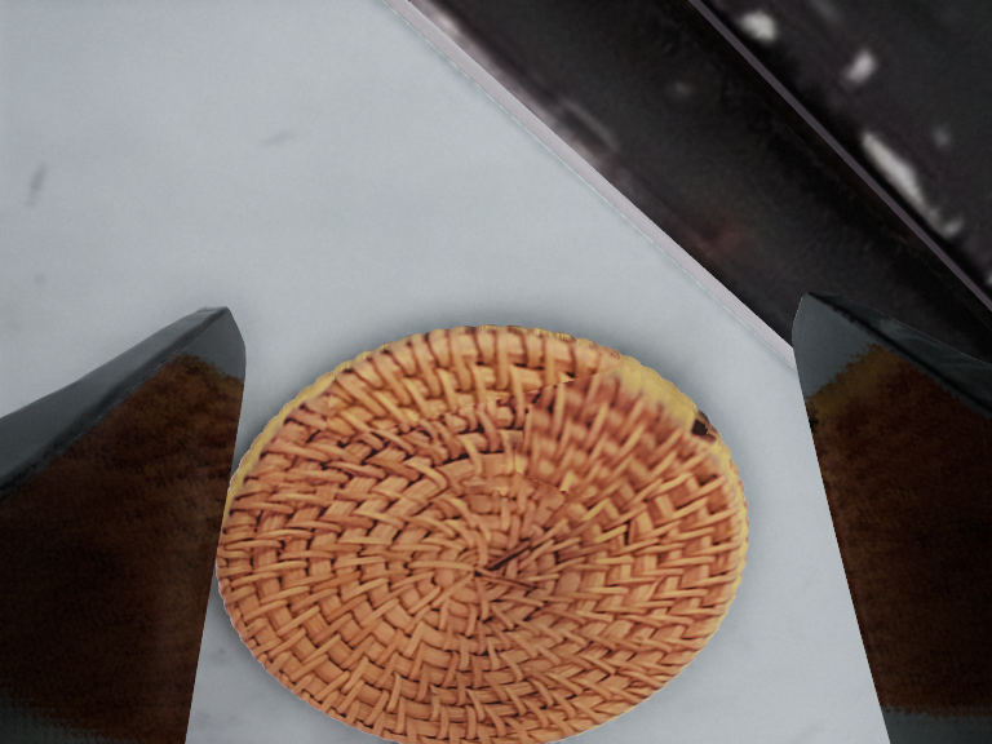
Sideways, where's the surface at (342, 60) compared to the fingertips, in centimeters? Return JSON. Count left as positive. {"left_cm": 2.4}
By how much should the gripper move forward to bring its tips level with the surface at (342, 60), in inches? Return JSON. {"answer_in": 1.4}
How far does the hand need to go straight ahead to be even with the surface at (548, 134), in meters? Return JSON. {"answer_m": 0.038}
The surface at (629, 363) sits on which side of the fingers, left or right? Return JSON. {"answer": "right"}
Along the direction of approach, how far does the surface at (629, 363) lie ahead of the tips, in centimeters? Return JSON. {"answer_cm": 0.7}
